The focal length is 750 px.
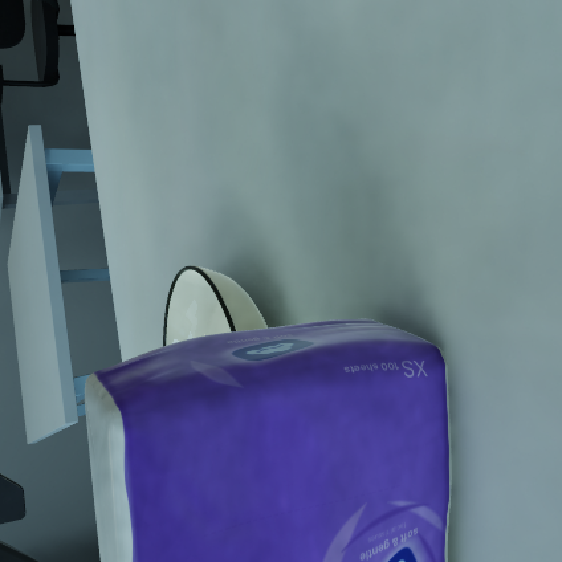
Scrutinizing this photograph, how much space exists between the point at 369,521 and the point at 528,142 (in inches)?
5.59

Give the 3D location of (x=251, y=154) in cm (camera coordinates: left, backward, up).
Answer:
(1.7, -44.0, 7.5)

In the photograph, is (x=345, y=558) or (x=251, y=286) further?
(x=251, y=286)

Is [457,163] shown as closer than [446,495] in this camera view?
Yes

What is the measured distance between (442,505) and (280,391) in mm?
83

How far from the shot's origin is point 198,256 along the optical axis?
560 millimetres

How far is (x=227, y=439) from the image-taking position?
0.25 metres

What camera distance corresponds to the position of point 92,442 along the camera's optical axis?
26.2cm

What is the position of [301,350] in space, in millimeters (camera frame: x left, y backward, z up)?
(-7, -266, -24)

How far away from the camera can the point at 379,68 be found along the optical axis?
0.980 ft

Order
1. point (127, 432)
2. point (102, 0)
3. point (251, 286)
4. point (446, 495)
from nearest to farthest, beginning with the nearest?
point (127, 432) → point (446, 495) → point (251, 286) → point (102, 0)

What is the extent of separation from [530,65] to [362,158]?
0.11 metres

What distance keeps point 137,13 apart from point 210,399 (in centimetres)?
50.2

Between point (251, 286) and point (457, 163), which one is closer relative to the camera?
point (457, 163)

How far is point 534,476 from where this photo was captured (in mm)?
242

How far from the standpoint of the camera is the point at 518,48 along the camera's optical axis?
0.735ft

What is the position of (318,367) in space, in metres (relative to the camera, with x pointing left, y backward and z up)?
(-0.013, -0.259, -0.030)

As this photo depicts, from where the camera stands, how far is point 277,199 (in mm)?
411

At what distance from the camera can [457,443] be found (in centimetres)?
28.0

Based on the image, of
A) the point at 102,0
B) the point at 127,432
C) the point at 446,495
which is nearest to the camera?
the point at 127,432

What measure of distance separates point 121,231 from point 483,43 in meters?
0.62

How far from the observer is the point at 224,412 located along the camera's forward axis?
0.806 ft

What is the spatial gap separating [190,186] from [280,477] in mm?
340
